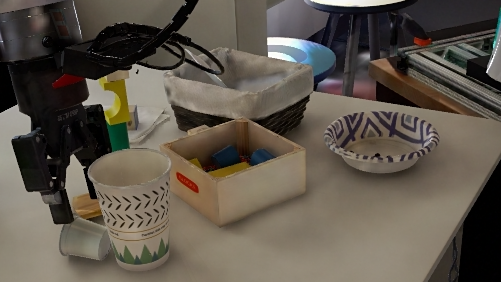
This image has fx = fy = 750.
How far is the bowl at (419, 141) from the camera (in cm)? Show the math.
Real size: about 14.5 cm
Opposite edges: (325, 142), (438, 142)
Size in pixels = 438 - 325 = 113 px
Distance = focal length * real size / size in pixels = 750 * 14.5 / 113 = 96.2 cm
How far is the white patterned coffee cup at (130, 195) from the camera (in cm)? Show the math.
Real size: about 13.2 cm
Opposite edges: (130, 149), (130, 269)
Size in pixels = 269 - 149 = 120 px
Distance = focal length * real size / size in pixels = 750 * 13.2 / 120 = 82.5 cm
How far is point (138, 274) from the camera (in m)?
0.81
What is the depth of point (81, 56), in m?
0.70
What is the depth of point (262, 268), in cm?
80.6
